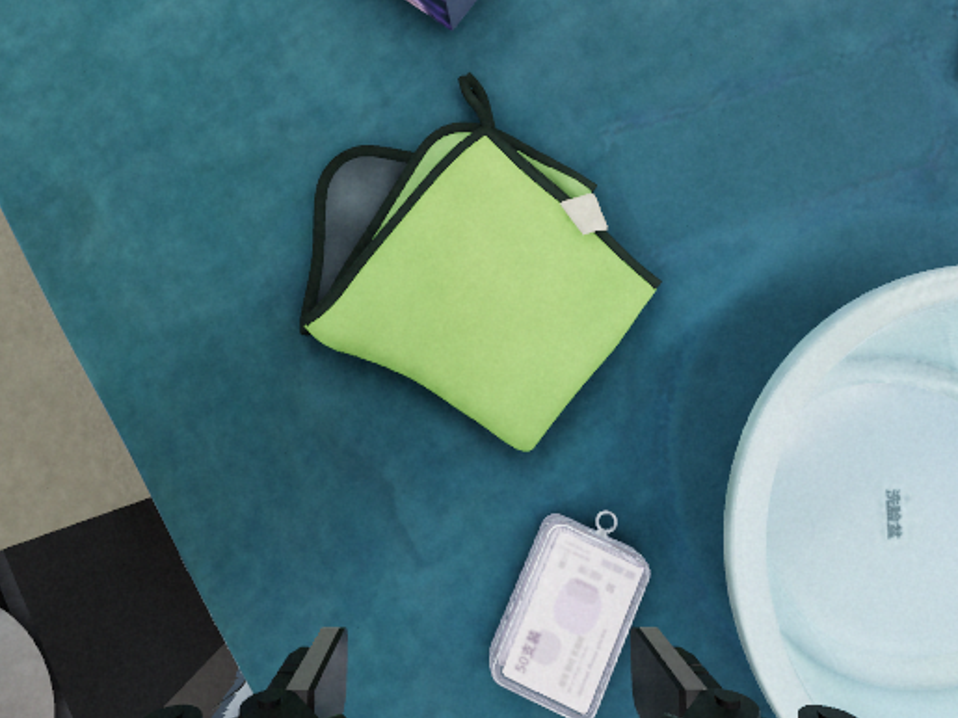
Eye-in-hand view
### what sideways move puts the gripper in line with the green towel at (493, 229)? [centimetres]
1.1 cm right

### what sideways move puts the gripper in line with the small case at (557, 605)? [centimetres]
4.3 cm right

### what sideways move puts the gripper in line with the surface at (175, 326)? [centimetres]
18.4 cm left

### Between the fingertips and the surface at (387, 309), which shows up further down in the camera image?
The fingertips

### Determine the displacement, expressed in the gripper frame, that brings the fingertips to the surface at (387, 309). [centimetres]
5.0 cm left, 12.1 cm up, 14.7 cm forward

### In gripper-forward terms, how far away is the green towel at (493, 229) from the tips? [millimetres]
149 mm

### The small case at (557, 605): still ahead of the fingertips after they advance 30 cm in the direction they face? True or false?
False

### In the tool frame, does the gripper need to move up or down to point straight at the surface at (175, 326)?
Up

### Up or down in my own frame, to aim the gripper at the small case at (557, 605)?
Down

